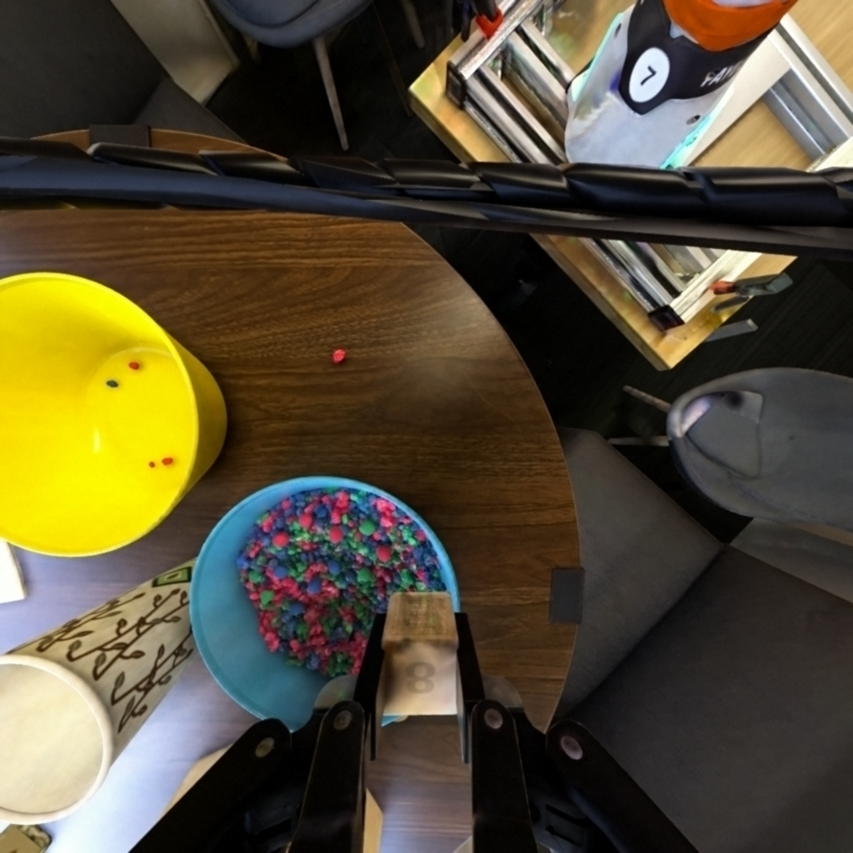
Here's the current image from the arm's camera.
The lateral and vertical move bringing the gripper in line with the blue bowl seen at (277, 685) is 4.1 in to the left and 3.8 in down.
Along the tool axis, the blue bowl seen at (277, 685) sits beyond the tool tip by 2.6 in.
